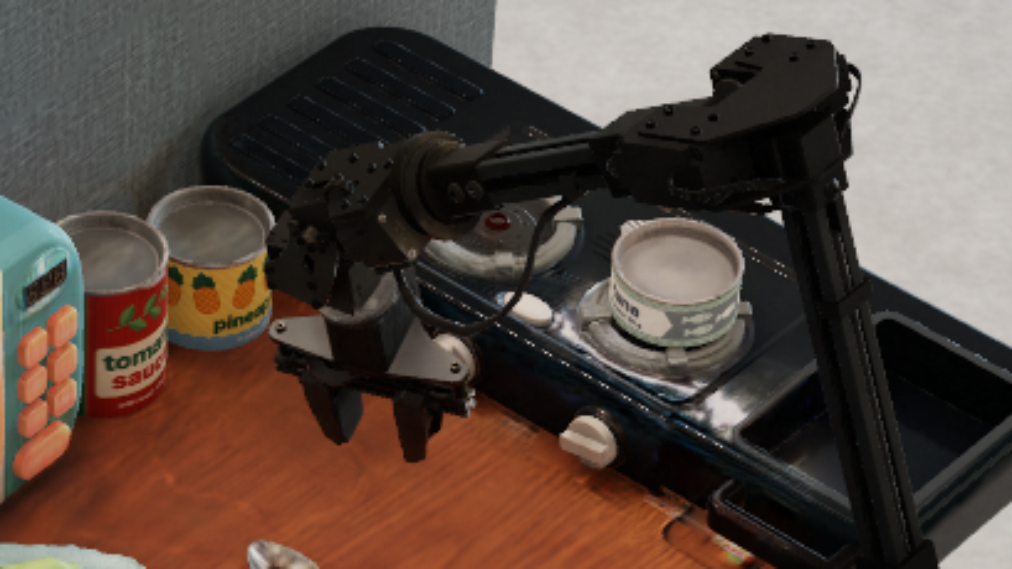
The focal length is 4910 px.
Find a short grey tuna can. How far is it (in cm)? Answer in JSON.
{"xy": [689, 268], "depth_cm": 247.7}
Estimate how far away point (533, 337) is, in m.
2.474
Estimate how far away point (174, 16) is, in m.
2.548
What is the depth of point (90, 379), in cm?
245.8
